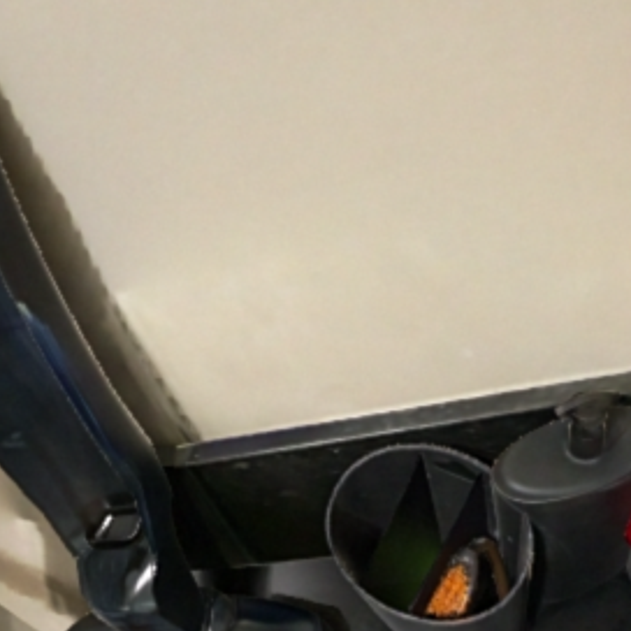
Measured in 3D, the distance from the black soap dispenser at (x=599, y=483) to the spot at pixel (x=613, y=156) is 18.3 cm.
Weighing the black caddy at (x=390, y=560) against the black soap dispenser at (x=599, y=483) for camera distance, the nearer is the black soap dispenser.
Comparing how far the spot at pixel (x=295, y=539) and the spot at pixel (x=68, y=346) are from the camera, the nearer is the spot at pixel (x=68, y=346).
Taking depth into account, the spot at pixel (x=237, y=483) and the black caddy at (x=390, y=560) are 13.0 cm apart.
Taking depth into account, the spot at pixel (x=68, y=346) and the spot at pixel (x=305, y=249) are 14.8 cm apart.
